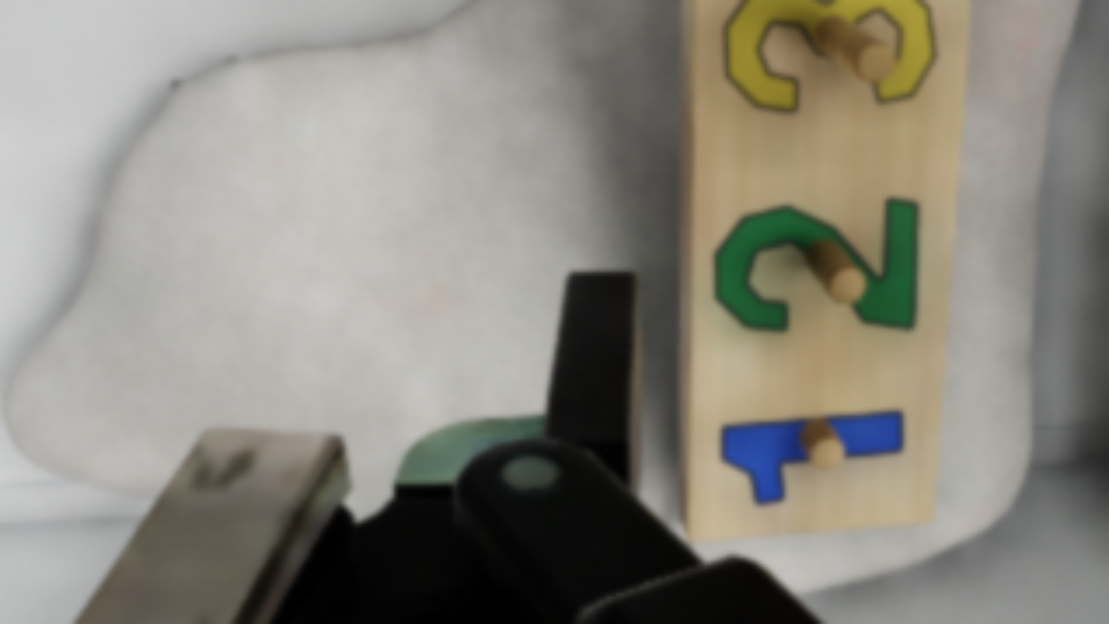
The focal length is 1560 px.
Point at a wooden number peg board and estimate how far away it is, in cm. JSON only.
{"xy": [800, 189], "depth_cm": 30.1}
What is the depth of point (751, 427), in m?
0.317
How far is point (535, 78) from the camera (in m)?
0.340
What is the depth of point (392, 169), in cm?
33.4
